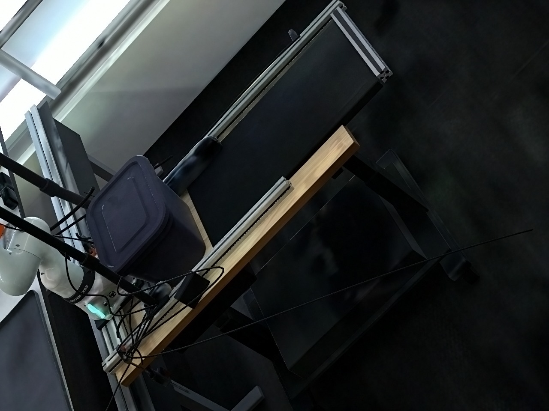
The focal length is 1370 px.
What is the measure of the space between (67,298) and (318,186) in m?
0.900

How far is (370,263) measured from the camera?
4465mm

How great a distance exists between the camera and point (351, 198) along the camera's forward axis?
15.380 ft

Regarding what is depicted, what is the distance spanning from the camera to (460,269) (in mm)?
4334

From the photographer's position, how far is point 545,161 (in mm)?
4451

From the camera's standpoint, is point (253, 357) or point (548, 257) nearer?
point (548, 257)

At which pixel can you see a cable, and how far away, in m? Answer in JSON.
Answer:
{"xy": [66, 256], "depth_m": 3.954}

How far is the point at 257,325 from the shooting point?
4704 millimetres

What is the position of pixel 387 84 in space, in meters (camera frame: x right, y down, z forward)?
(0.428, -0.463, 5.216)

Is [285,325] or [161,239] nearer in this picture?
[161,239]

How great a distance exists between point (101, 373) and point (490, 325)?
6.398 ft

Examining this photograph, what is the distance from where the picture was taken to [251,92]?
4397 mm

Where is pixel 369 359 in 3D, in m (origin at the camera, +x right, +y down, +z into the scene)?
(0.319, 0.516, 4.578)

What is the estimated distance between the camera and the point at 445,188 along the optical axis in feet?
15.478

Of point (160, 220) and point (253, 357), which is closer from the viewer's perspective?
point (160, 220)

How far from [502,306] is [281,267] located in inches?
33.49

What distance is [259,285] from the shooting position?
4.813 m

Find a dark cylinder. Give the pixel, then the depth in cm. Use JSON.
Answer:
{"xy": [173, 181], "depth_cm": 440.8}

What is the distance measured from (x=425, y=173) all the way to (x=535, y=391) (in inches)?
41.47
